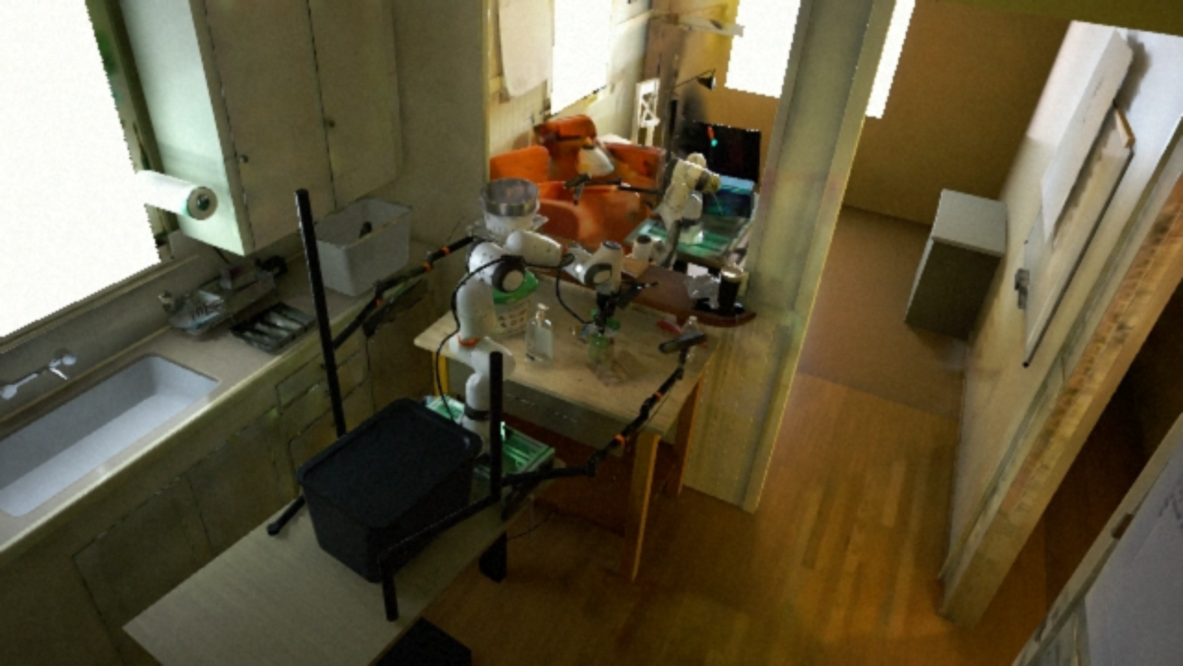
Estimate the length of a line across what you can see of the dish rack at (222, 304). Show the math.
Actual size ≈ 39.8 cm
Edges: (173, 314), (262, 262)
Size in pixels = √((262 − 173)² + (314 − 262)²) = 103 px
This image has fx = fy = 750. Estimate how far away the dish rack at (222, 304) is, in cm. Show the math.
Distance from the camera = focal length × actual size ÷ size in pixels = 750 × 39.8 ÷ 103 = 289.8 cm
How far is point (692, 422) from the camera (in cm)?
329.3
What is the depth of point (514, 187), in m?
3.307
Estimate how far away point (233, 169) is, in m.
2.570
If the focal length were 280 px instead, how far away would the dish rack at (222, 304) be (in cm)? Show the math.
Distance from the camera = focal length × actual size ÷ size in pixels = 280 × 39.8 ÷ 103 = 108.2 cm
